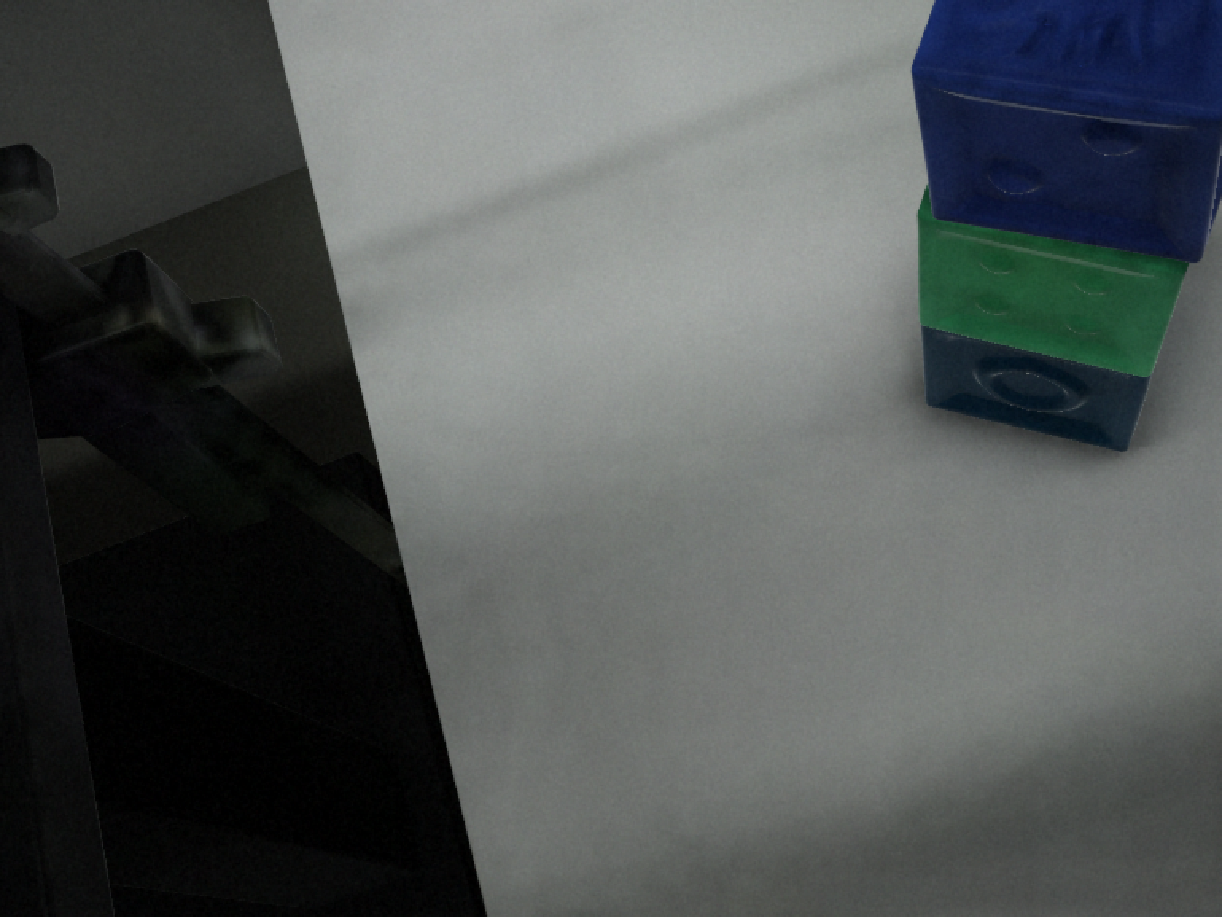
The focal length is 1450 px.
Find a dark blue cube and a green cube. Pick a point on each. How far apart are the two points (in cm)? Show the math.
Dark blue cube: pixel (1017, 382), depth: about 37.0 cm
Green cube: pixel (1055, 317), depth: about 32.6 cm
Difference in the image plane: about 1.3 cm
Depth difference = 37.0 - 32.6 = 4.4 cm
Distance = sqrt(difference in the image plane^2 + depth difference^2) = sqrt(1.3^2 + 4.4^2) = 4.6 cm
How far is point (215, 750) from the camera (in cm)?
60.2
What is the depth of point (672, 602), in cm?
39.9
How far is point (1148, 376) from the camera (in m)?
0.334
